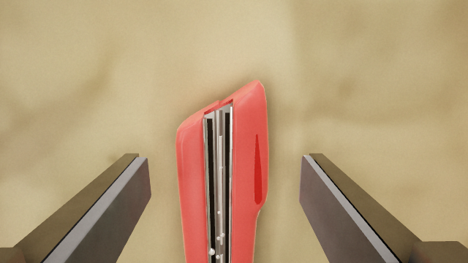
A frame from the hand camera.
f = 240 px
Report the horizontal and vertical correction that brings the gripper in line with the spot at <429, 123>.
right 7.6 centimeters; up 1.3 centimeters

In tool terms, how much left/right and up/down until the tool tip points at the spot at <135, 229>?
left 4.0 centimeters; down 3.5 centimeters

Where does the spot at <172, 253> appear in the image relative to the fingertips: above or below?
below

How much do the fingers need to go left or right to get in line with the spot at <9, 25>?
left 6.5 centimeters

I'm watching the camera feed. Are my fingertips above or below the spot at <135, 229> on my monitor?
above

